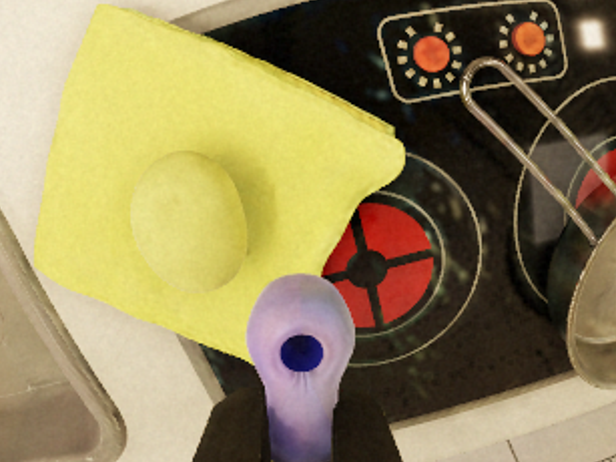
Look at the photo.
Give me the depth of the yellow potato at pixel <179, 185>.
(A) 114 millimetres
(B) 162 millimetres
Answer: A
Between the spot at <346, 197> and the yellow potato at pixel <179, 185>, what's the distance?
(A) 18 millimetres
(B) 32 millimetres
(C) 98 millimetres
(D) 56 millimetres
Answer: D
The spot at <217, 328> is less than 90 millimetres from camera, true?
(A) No
(B) Yes
Answer: A
From the camera's viewpoint, is the spot at <346, 197> closer in than the spot at <93, 402>?
(A) No
(B) Yes
Answer: B
